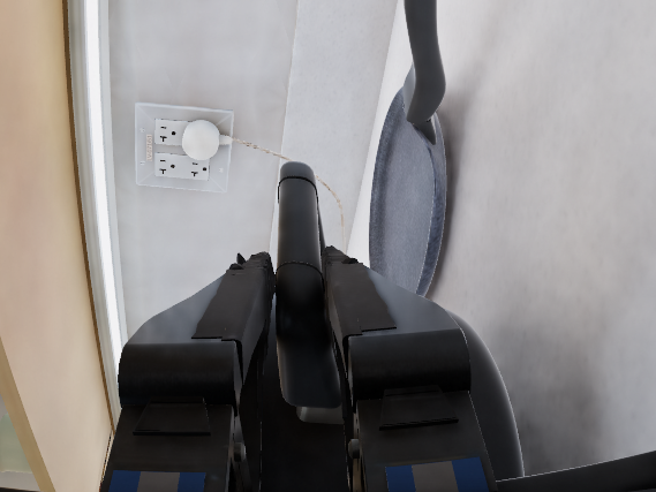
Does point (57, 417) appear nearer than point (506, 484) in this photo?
No

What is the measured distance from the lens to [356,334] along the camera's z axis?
95 mm

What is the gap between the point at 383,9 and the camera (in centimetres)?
60.6

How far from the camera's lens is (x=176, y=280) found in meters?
0.843

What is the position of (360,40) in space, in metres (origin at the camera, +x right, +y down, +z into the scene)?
(0.036, -0.218, 0.627)

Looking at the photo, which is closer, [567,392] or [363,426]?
[363,426]

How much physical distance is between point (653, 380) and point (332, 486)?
4.59 inches

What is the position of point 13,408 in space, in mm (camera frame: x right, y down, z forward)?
(-280, 154, 491)

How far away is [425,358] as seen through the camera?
0.298 ft

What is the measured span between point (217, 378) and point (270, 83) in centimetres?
60.9

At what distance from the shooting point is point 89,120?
0.569 meters

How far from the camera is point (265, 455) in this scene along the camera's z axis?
18.8cm

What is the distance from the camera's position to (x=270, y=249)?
0.806 meters

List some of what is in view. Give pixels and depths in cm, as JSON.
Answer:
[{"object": "blue-grey flat pan", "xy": [400, 157], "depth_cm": 55.1}, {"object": "white plug", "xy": [195, 143], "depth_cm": 66.6}]

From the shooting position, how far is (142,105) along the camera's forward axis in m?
0.661

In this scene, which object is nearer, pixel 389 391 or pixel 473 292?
pixel 389 391

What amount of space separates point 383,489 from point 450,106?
38.9 cm

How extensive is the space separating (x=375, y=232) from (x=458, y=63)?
0.230 metres
